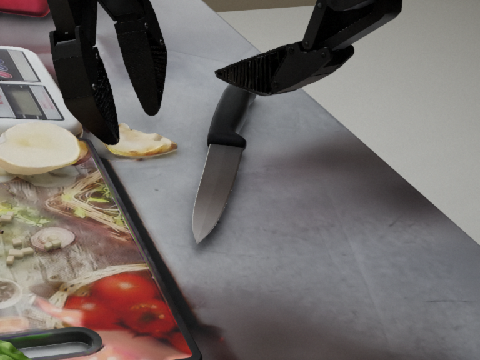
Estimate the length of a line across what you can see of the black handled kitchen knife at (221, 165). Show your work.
Real size: about 2.6 cm
Opposite edges: (205, 162), (238, 168)
Size in pixels = sqrt((238 - 205)^2 + (168 - 162)^2) = 34 px
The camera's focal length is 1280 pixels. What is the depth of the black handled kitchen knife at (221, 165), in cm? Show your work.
Depth = focal length * real size / size in pixels = 1280 * 2.6 / 34 = 97.9 cm
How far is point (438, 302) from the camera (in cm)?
84.0
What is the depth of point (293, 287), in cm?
84.4
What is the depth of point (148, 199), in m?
0.941
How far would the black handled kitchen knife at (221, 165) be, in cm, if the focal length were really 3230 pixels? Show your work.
Depth = focal length * real size / size in pixels = 3230 * 2.6 / 34 = 247.0 cm
